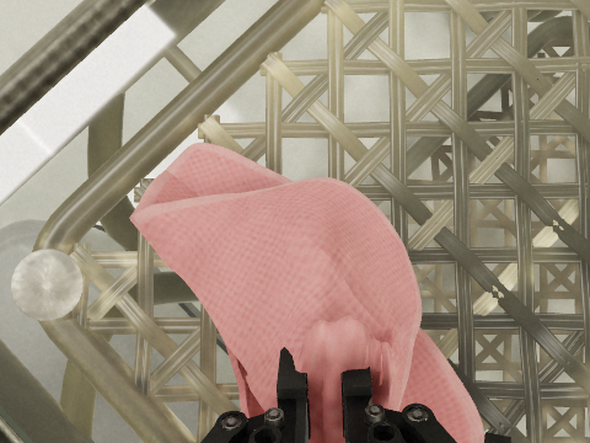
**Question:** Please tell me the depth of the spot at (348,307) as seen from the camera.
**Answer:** Looks like 180 millimeters.

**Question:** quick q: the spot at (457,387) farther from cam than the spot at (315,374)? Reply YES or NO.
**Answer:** YES.

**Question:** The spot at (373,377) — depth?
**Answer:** About 163 millimeters.

